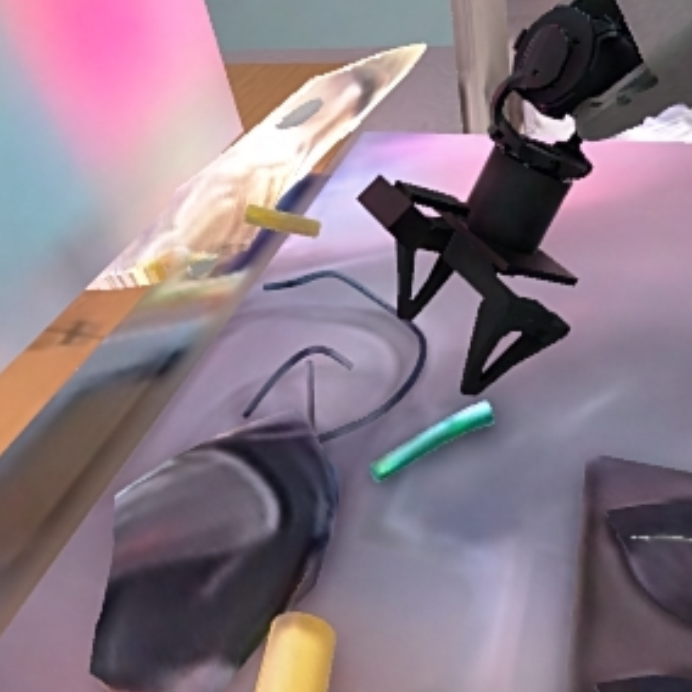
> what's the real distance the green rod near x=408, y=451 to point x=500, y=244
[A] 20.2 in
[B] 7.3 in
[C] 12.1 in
B
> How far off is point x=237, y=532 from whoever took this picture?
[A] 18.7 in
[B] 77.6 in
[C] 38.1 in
A
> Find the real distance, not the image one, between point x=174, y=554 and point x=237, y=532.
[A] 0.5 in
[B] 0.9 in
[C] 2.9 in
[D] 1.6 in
D
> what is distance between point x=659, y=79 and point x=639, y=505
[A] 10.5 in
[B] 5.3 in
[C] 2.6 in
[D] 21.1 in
A
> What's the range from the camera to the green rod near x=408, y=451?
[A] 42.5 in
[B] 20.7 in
B
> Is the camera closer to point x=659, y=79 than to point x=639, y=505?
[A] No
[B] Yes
B
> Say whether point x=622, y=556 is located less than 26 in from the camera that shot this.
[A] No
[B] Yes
B
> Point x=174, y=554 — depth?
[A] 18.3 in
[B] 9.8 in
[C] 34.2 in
A
